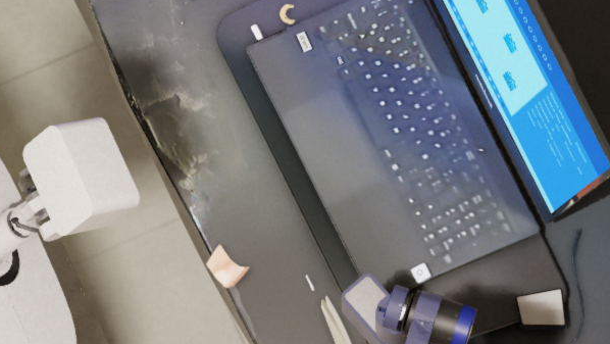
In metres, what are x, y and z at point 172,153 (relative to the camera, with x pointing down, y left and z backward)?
(-0.023, 0.167, -4.311)

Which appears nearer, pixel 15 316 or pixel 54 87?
pixel 15 316

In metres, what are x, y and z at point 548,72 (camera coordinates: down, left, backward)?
(-0.119, -0.293, -4.097)

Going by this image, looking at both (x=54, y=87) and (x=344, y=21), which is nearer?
(x=344, y=21)

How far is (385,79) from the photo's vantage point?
4297 millimetres

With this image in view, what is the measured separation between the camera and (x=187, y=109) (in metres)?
4.324

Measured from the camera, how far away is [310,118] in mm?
4287

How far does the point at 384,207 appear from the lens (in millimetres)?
4259

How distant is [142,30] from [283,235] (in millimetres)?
324

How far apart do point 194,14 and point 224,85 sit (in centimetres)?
10.1

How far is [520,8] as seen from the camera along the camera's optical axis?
410.4cm

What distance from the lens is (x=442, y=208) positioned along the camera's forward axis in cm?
425.7

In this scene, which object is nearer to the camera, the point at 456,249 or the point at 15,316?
the point at 15,316

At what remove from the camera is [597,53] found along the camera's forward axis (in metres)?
4.332

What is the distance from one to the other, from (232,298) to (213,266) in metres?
0.046

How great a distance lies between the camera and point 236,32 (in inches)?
170.37

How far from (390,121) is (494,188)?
0.156m
